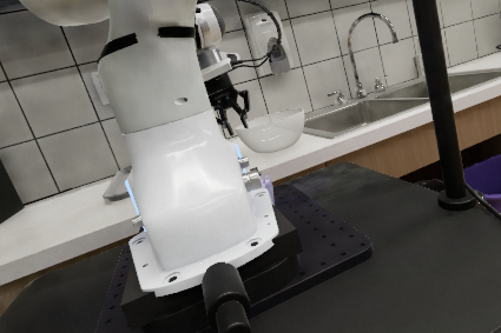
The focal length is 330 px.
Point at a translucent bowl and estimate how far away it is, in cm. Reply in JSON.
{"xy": [279, 135], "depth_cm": 85.7}
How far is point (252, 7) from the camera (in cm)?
133.7
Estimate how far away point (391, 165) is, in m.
0.952
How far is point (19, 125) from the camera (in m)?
1.107
